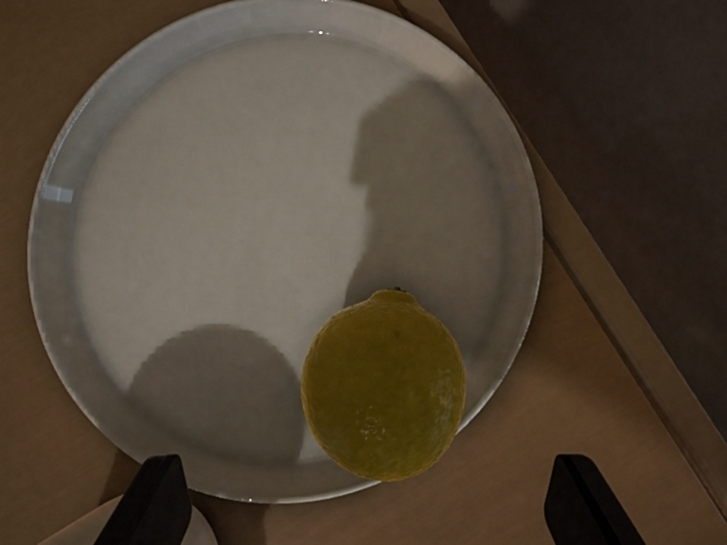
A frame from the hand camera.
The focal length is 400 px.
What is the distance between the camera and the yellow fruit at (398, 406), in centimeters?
13.9 centimeters.

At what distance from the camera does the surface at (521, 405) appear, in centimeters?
21.5 centimeters.

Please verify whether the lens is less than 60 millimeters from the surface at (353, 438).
Nope.

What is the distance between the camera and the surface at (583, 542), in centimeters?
8.0 centimeters.

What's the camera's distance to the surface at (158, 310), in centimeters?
21.5 centimeters.

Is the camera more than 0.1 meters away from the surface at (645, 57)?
Yep.

